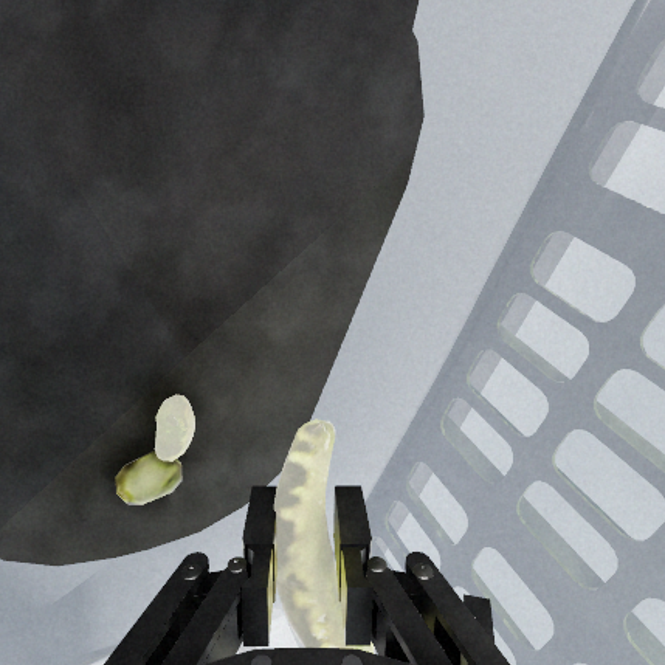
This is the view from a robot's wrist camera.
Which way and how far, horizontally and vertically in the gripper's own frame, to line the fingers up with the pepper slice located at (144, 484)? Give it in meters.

Shift 0.058 m to the left and 0.020 m down.

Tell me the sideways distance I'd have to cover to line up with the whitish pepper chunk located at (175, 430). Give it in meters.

My estimate is 0.044 m to the left.

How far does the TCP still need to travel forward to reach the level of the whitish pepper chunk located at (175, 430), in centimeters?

Roughly 3.6 cm ahead of the tips.

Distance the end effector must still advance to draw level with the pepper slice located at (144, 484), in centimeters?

Around 3.8 cm to go.

